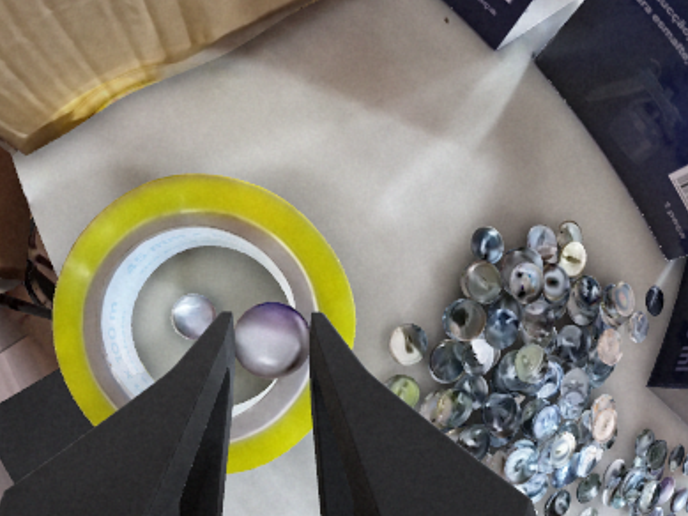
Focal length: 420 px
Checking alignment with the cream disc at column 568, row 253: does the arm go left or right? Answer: right
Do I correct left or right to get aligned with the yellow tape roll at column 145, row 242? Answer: left
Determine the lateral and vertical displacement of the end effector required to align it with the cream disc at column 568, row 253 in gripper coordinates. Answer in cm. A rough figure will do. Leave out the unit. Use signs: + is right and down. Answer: 16, 3
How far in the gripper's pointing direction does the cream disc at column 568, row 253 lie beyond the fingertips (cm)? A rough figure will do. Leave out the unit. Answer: 8
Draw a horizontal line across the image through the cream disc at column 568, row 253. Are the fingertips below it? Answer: yes
